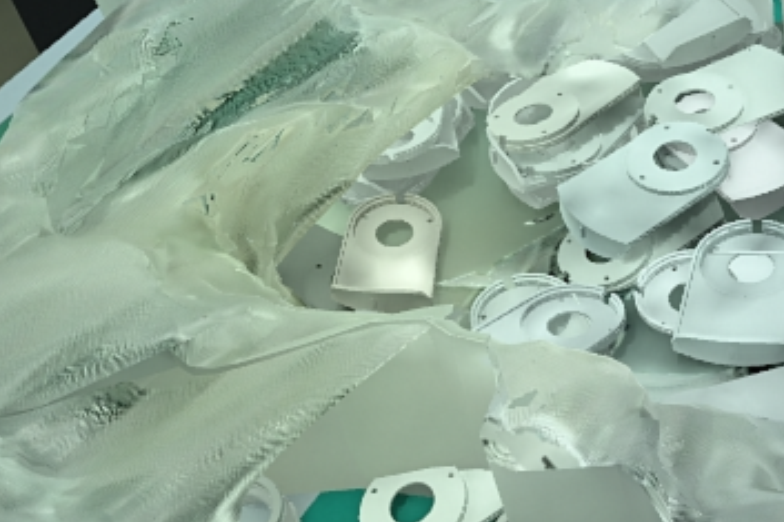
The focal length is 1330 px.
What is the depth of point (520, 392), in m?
0.539
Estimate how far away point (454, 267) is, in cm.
71.5
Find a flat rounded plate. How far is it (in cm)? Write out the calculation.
Pixel: (618, 192)
Edges: (570, 233), (721, 138)
Size in the image = √((721 - 570)² + (233 - 138)²) = 178 px
True size ≈ 9.1 cm
Distance from the camera = focal length · true size / size in the image = 1330 · 9.1 / 178 = 68.0 cm
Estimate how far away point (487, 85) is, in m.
0.819
